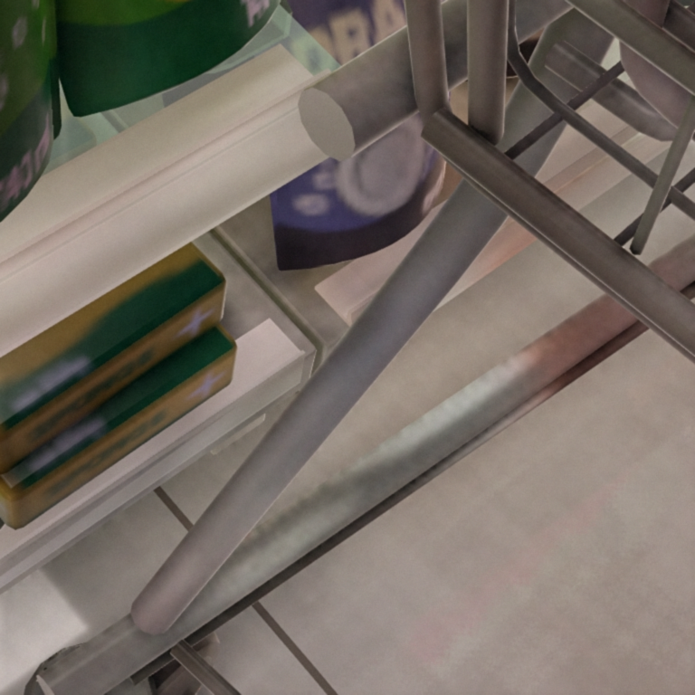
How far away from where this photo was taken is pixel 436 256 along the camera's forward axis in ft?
1.46

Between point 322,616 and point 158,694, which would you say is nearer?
point 158,694

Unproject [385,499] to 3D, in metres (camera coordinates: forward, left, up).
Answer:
(0.636, -0.016, -0.064)

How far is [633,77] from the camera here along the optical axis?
0.27 metres

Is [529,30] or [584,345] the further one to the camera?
[584,345]

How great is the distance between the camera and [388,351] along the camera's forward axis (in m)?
0.47

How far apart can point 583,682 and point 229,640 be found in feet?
0.57

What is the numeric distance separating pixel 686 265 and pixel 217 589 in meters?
0.27

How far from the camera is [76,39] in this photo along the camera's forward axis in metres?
0.37

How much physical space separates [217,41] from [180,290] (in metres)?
0.13

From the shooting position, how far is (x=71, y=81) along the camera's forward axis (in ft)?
1.25

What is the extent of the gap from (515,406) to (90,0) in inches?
13.60

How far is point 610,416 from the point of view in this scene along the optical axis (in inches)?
32.37

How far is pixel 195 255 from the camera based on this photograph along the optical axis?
0.51 meters

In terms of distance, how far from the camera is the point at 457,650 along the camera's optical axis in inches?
29.27

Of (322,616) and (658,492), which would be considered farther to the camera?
(658,492)

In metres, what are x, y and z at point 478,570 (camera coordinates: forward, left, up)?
(0.766, -0.066, -0.112)

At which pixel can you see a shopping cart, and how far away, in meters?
(657, 52), 0.224 meters
